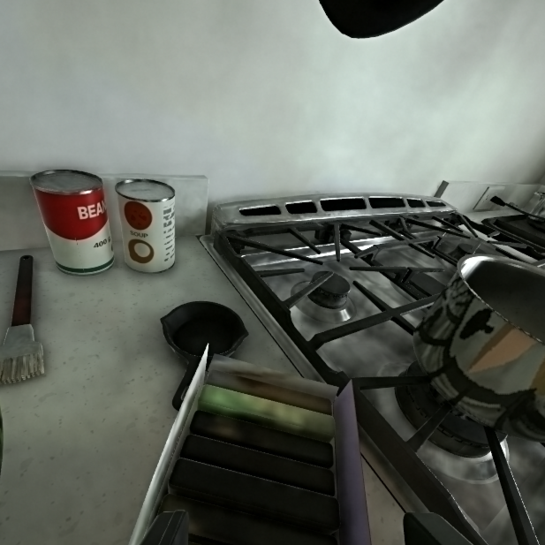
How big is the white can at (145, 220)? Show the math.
Actual size ≈ 13.3 cm
Opposite edges: (145, 179), (145, 273)
Apparent size = 273 - 179 = 94 px
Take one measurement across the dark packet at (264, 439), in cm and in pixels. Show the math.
Actual size ≈ 7.9 cm
Opposite edges: (191, 421), (333, 456)
Apparent size = √((333 - 191)² + (456 - 421)²) = 146 px
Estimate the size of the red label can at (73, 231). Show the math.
Actual size ≈ 13.7 cm
Opposite edges: (64, 169), (80, 276)
Apparent size = √((80 - 64)² + (276 - 169)²) = 108 px
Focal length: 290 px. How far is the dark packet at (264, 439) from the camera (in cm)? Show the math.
Distance from the camera = focal length × actual size / apparent size = 290 × 7.9 / 146 = 15.7 cm
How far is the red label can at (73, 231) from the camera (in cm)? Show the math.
Distance from the camera = focal length × actual size / apparent size = 290 × 13.7 / 108 = 36.8 cm
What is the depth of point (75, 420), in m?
0.251
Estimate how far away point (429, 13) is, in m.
0.505
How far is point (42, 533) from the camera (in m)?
0.193
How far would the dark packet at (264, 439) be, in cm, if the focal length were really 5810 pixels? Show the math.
Distance from the camera = focal length × actual size / apparent size = 5810 × 7.9 / 146 = 314.4 cm
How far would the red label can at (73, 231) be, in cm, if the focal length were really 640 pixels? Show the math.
Distance from the camera = focal length × actual size / apparent size = 640 × 13.7 / 108 = 81.2 cm
